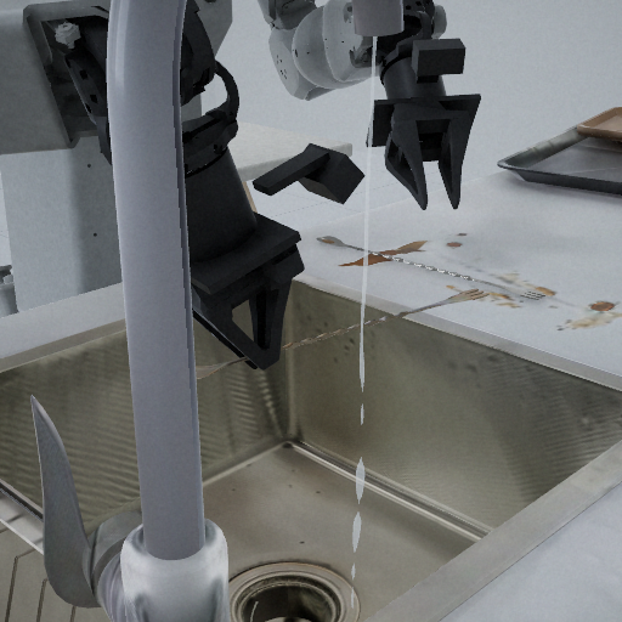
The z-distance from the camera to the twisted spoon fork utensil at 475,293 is 751 mm.
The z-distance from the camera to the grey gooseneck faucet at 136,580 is 361 mm.
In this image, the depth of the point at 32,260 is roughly 1139 mm.
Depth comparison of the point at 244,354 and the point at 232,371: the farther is the point at 232,371.
